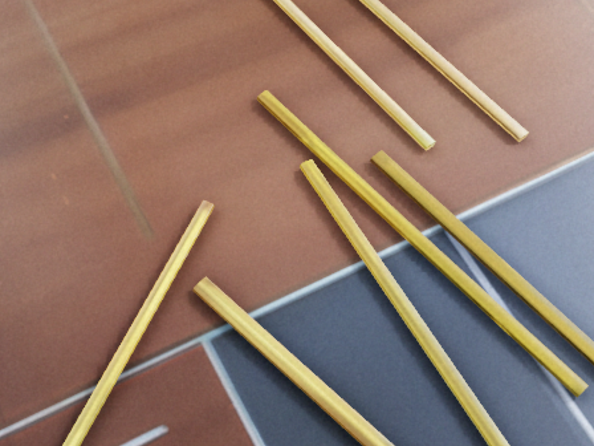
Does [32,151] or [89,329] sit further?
[32,151]

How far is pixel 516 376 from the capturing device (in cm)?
43.6

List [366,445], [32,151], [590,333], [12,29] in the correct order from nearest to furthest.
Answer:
1. [366,445]
2. [590,333]
3. [32,151]
4. [12,29]

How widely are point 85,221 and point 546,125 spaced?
0.276 meters

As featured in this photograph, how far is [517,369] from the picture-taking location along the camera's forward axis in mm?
438

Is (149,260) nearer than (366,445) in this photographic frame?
No

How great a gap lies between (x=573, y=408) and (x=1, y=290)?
29.7cm

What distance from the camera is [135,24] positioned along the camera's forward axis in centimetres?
53.4

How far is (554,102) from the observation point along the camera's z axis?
52.4 cm

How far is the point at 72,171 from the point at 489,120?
247 millimetres

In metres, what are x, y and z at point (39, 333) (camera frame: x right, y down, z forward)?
(-0.130, 0.056, 0.430)

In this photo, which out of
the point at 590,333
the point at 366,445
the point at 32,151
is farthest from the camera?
the point at 32,151

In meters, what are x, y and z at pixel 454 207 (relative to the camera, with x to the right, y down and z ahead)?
(0.088, -0.009, 0.483)

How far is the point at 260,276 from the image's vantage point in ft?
1.489

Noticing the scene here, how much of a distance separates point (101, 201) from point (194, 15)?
14.5cm

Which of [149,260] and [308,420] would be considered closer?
[308,420]

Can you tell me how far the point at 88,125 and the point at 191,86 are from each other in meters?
0.066

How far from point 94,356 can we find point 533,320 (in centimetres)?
22.7

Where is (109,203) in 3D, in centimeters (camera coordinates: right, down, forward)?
(-10.3, -1.1, 47.0)

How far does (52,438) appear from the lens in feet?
1.329

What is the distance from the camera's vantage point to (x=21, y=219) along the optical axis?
18.16 inches

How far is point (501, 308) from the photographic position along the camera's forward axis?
449 millimetres

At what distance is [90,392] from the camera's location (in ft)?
1.369
